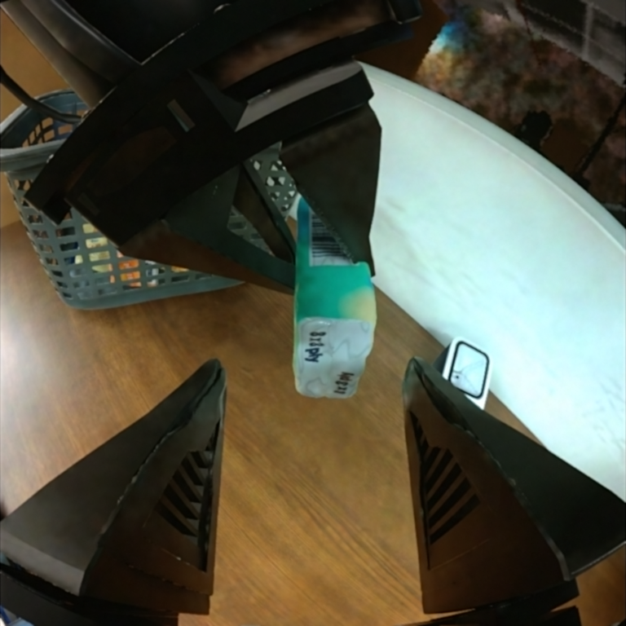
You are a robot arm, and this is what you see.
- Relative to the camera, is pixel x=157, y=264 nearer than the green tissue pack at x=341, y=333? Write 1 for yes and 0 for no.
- 0
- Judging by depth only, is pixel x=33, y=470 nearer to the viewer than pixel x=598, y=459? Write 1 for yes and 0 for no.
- 1
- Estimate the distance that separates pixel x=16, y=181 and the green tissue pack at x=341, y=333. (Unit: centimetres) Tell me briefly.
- 73.8cm or so.
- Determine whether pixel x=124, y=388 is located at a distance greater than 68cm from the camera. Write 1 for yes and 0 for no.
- 0
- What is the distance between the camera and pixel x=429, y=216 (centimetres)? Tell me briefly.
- Looks like 50.2cm.
